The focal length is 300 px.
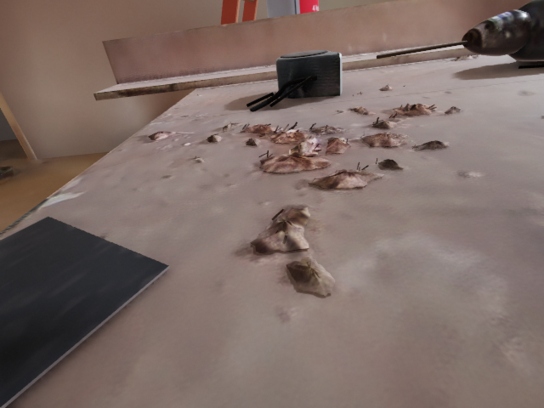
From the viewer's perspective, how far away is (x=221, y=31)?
515mm

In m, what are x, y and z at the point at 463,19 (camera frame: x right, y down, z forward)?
(0.313, -0.300, 0.494)

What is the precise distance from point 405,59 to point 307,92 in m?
0.220

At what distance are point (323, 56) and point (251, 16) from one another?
140.6cm

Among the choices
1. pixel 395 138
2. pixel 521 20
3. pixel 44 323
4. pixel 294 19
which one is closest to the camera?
pixel 44 323

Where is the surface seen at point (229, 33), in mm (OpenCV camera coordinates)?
(-72, -291, 516)

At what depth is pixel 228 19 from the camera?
1.185 meters

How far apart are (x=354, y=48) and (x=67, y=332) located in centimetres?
56.6

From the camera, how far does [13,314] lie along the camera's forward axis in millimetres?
100

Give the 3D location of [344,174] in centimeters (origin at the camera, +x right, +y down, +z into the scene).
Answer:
(3.7, -1.5, 15.3)

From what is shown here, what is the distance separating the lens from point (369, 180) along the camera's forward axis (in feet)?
0.496

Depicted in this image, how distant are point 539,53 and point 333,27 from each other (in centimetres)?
29.0

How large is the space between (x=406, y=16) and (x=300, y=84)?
12.98 inches

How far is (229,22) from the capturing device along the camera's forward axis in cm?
118.9

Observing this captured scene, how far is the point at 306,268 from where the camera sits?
0.100 meters

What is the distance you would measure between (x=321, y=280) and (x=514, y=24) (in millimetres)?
384

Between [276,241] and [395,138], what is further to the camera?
[395,138]

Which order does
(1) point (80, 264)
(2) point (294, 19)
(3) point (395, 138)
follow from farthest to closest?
(2) point (294, 19), (3) point (395, 138), (1) point (80, 264)

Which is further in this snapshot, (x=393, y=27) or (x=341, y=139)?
(x=393, y=27)

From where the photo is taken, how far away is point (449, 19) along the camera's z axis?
1.622 feet

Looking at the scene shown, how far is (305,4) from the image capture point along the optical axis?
866 mm

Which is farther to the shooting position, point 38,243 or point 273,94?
point 273,94

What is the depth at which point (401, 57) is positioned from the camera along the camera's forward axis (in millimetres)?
448
